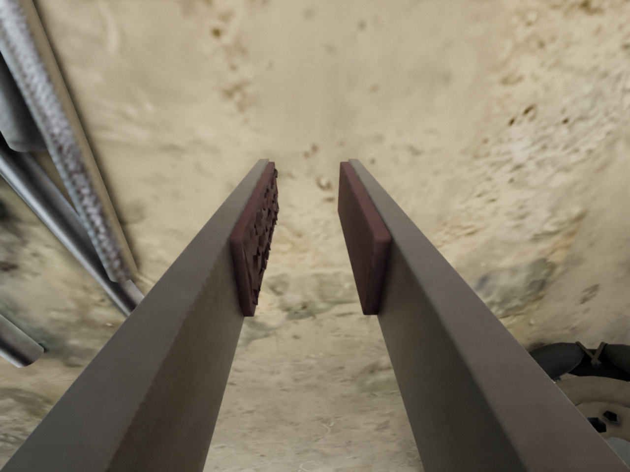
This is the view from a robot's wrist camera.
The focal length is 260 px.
Determine whether the silver metal rod near <41, 99> is positioned at a distance of less than 0.06 metres from the camera. (yes/no)
Answer:
no
Judging by depth only, is pixel <599, 358> nearer to the viewer than pixel <483, 459>? (yes/no)
Answer:
no
Pixel <261, 266> is how far from the camera? (in m) Number only.
Answer:
0.063
Would you say pixel <10, 140> lies more than 0.057 metres from where the camera is? (yes/no)
Answer:
yes
Depth-wise, pixel <86, 209> or pixel <505, 387>: which comes first?
Answer:
pixel <505, 387>
What's the length of the vector from pixel <505, 387> to pixel <94, 205>? (in m) Number only.
Answer:
0.142
